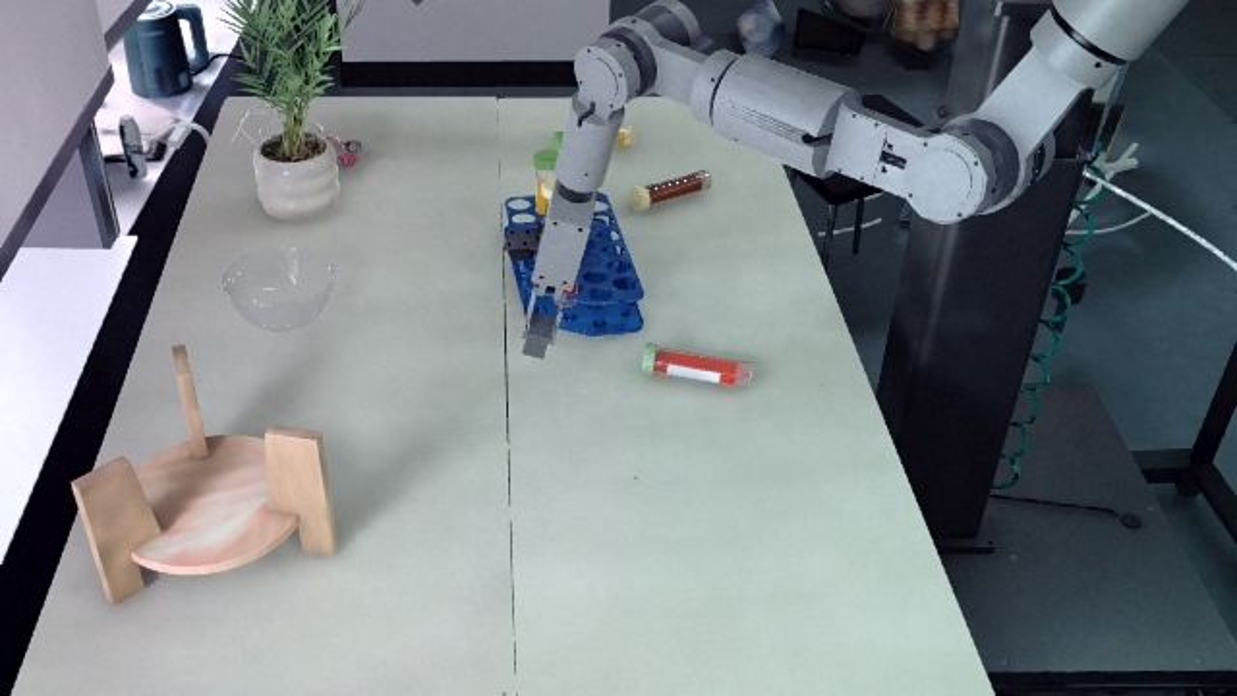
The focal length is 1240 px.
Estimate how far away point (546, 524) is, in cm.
116.4
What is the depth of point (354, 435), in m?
1.26
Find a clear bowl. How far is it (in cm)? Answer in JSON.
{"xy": [287, 281], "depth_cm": 144.8}
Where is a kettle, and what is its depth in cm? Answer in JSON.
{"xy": [147, 41], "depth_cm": 258.9}
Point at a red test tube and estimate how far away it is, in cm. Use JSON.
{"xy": [716, 374], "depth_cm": 132.8}
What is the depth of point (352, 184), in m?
1.67
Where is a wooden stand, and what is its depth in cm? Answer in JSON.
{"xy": [180, 499], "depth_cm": 110.6}
